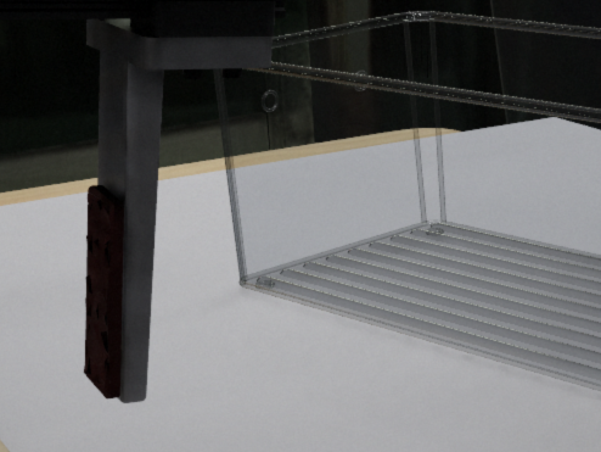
1. What distance separates pixel (241, 52) from the camera in inches?
Depth: 12.8 inches.
2. Length of the straight line joining pixel (150, 256) and pixel (241, 52) in inches?
About 1.7 inches apart.
3. What's the camera's distance to pixel (194, 32) in inches?
Roughly 12.6 inches.
